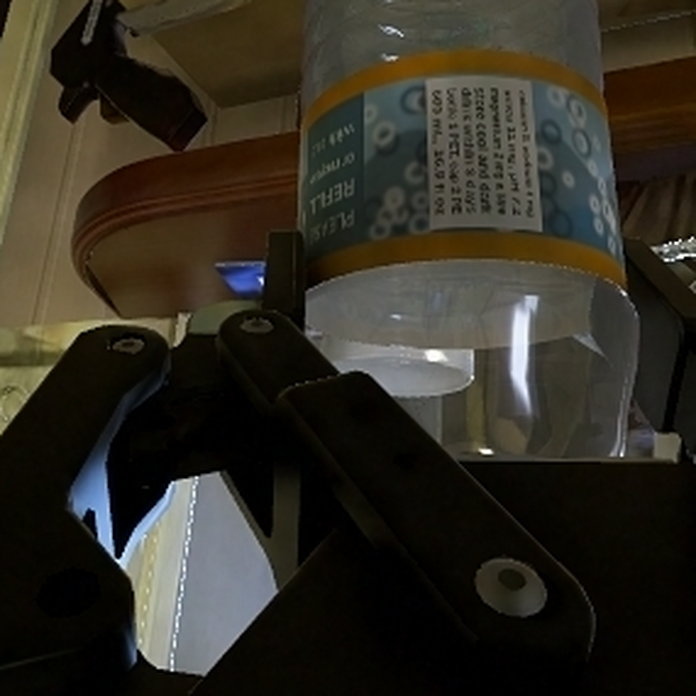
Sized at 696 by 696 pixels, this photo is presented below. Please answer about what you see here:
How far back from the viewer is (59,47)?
552 millimetres

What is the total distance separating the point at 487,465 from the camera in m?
0.10

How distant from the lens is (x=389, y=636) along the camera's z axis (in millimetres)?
76

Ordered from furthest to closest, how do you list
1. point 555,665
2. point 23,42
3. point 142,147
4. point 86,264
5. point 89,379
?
point 23,42
point 142,147
point 86,264
point 89,379
point 555,665

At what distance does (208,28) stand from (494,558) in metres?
0.55

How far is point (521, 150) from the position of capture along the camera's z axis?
0.445 feet

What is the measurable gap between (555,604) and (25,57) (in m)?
0.93

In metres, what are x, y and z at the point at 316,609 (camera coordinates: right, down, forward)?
(-0.003, 0.024, 0.078)

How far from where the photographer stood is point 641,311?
0.15 metres

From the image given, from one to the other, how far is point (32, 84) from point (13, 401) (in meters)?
0.37

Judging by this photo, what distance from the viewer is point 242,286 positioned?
60.1cm

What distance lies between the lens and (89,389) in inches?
3.97

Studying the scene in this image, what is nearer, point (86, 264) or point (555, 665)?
point (555, 665)

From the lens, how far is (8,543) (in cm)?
7.8

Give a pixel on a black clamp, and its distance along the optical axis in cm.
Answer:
[74, 62], 54.1 cm

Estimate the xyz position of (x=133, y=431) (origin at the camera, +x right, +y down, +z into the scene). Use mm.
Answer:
(-29, 11, 110)

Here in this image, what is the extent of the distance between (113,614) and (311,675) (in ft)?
0.06

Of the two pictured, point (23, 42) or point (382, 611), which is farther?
point (23, 42)
